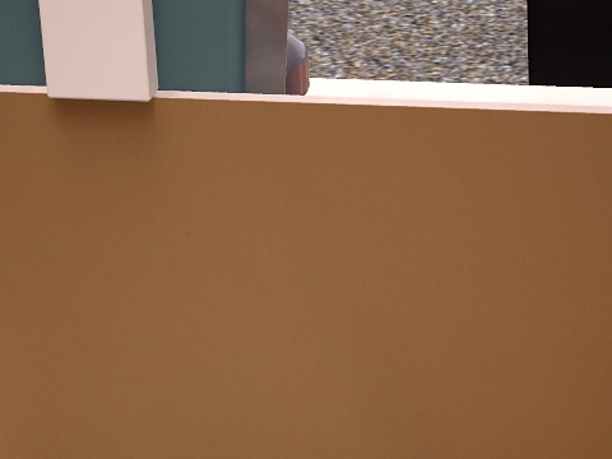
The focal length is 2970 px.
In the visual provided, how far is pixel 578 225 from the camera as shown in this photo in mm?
491

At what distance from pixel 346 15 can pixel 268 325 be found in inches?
71.66

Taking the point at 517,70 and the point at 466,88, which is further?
the point at 517,70

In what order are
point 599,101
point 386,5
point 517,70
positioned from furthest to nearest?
point 386,5
point 517,70
point 599,101

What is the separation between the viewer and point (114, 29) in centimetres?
49.1

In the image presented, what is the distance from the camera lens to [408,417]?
51.3cm

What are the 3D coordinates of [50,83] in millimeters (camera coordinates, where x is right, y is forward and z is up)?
(-43, 498, 25)

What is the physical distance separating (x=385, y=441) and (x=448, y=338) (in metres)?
0.024

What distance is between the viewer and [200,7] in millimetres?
493

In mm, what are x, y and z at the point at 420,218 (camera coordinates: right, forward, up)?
(19, 497, 2)

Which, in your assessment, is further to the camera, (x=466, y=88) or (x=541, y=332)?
(x=466, y=88)

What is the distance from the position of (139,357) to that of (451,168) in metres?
0.069

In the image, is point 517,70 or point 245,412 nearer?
point 245,412

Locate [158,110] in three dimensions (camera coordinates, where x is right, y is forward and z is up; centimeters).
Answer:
(-2.5, 49.9, 2.0)

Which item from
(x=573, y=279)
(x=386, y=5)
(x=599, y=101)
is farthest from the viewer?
(x=386, y=5)

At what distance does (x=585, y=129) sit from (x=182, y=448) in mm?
97

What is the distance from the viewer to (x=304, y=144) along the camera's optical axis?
1.627 ft

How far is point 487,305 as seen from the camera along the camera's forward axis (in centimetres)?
50.1

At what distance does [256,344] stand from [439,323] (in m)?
0.033

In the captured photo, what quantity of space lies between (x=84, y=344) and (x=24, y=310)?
1.2cm

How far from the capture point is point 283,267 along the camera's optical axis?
50.6cm

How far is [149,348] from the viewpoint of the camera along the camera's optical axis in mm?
519

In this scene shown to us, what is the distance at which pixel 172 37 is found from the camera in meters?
0.496
